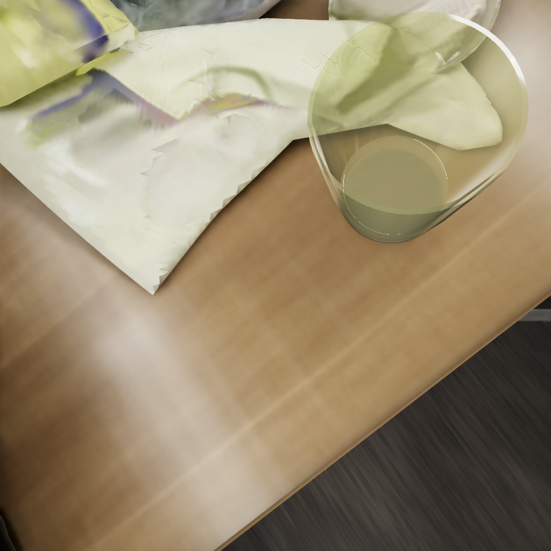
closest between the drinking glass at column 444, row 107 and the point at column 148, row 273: drinking glass at column 444, row 107
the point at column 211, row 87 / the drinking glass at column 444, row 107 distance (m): 0.127
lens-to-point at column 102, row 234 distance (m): 0.250
